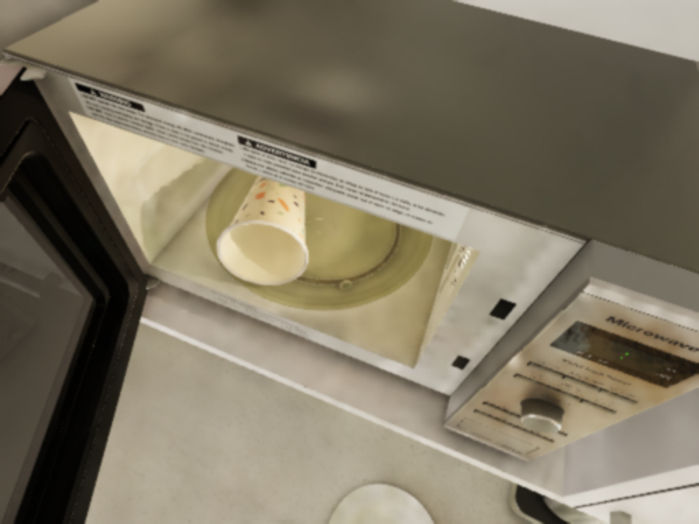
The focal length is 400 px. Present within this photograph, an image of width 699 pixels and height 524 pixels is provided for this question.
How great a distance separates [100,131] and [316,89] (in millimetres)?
188

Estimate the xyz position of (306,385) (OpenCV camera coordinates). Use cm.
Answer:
(-4.6, 13.2, 43.2)

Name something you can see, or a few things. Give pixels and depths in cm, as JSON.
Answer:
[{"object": "patterned paper cup", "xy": [279, 239], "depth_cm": 47.3}]

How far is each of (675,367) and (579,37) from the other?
29.6 cm

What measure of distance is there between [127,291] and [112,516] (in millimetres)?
616

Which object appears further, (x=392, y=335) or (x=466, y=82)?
(x=392, y=335)

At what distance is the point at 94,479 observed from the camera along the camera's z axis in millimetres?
353

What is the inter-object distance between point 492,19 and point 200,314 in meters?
0.427

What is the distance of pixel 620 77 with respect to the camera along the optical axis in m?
0.323

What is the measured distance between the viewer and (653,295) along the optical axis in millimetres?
195

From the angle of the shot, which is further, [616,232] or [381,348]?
[381,348]

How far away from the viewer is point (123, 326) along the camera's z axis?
40.8 centimetres

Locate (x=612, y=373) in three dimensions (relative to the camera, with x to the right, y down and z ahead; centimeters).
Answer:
(15.7, 6.6, 24.1)

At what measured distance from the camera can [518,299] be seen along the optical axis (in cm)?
27.0

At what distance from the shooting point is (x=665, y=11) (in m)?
0.101

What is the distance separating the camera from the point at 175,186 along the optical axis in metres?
0.467

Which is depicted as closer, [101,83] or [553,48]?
[101,83]

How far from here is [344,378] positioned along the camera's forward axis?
440 millimetres
